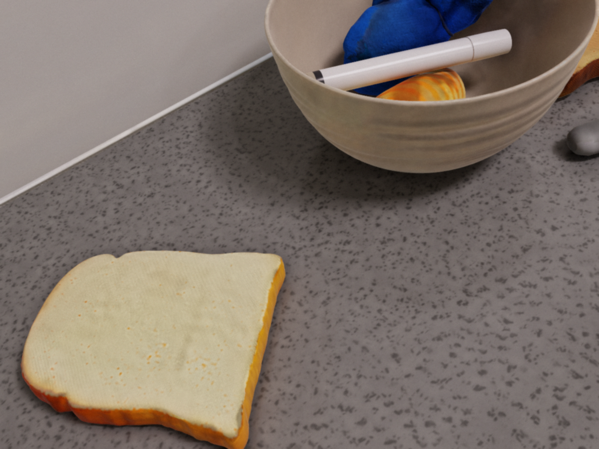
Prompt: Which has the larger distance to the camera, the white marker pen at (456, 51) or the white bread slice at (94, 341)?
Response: the white marker pen

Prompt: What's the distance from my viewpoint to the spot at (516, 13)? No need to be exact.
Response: about 0.41 m

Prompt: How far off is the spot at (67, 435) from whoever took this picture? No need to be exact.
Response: about 0.30 m

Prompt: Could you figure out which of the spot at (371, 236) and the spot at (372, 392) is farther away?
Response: the spot at (371, 236)

